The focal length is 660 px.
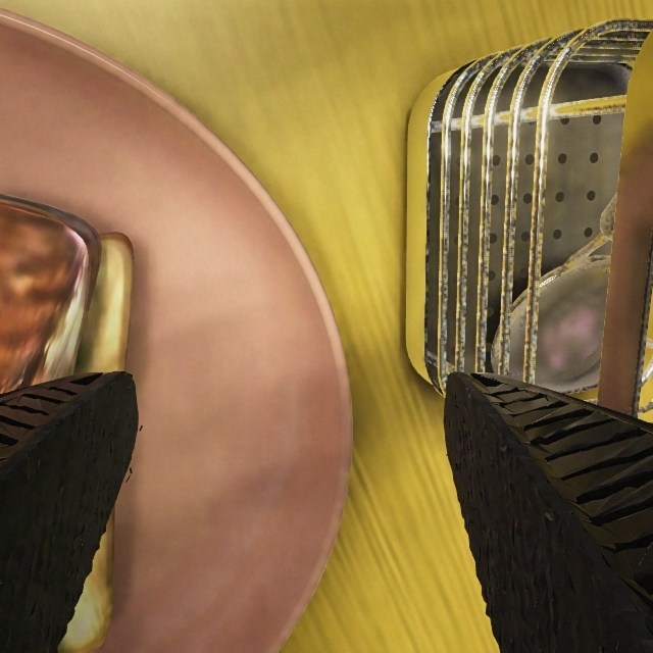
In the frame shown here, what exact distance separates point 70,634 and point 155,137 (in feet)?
0.443

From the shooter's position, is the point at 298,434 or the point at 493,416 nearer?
the point at 493,416

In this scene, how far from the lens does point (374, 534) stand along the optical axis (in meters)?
0.226

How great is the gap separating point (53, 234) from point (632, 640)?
134 mm

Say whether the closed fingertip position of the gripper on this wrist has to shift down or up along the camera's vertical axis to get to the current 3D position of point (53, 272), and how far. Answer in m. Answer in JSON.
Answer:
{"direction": "up", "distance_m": 0.021}

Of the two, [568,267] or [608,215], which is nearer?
[608,215]

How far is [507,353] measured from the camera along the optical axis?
15.0 cm

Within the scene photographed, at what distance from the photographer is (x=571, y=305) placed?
0.203m

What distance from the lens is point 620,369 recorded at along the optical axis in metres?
0.114

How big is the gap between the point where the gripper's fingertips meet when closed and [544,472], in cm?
4.3

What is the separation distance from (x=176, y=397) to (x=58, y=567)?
124mm

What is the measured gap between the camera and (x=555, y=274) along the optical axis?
178 millimetres

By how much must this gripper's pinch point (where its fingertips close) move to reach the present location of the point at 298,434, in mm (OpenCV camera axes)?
(-3, 23, 102)

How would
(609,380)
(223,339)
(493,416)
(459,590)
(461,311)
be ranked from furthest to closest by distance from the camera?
(459,590)
(223,339)
(461,311)
(609,380)
(493,416)

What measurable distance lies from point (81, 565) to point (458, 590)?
19.9 cm

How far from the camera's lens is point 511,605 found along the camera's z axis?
0.206 feet

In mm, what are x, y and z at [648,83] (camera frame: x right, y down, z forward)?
(51, -38, 103)

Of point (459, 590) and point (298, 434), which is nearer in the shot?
point (298, 434)

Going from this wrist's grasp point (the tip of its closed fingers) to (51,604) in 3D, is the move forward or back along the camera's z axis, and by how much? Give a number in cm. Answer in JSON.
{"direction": "back", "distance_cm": 2.7}

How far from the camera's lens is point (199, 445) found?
196mm

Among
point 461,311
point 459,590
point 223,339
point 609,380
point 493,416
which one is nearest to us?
point 493,416

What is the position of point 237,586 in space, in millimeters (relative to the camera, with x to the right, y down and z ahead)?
(-28, 80, 202)

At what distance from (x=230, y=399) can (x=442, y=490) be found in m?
0.086

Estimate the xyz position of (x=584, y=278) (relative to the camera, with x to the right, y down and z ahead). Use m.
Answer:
(0.076, -0.014, 0.194)

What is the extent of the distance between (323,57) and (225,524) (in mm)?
141

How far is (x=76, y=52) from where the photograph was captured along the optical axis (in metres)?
0.136

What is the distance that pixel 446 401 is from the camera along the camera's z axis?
3.55 inches
